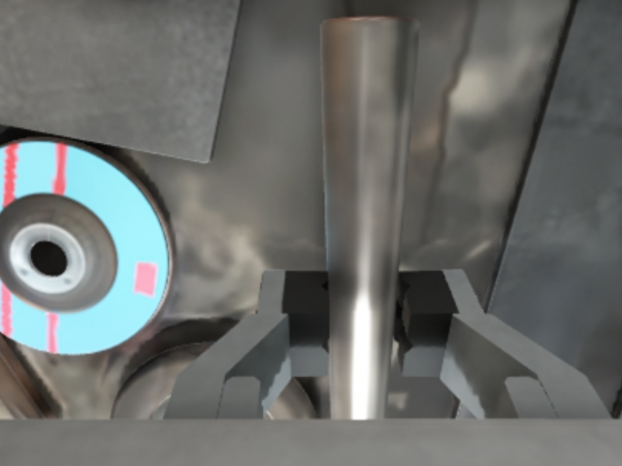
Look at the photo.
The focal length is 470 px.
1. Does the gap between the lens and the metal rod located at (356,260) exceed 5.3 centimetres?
Yes.
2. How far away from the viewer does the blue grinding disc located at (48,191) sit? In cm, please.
~17.2 centimetres.
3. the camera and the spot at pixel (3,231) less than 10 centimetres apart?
No.
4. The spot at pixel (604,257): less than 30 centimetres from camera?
Yes.
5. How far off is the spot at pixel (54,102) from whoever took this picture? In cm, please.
~16.6 centimetres.
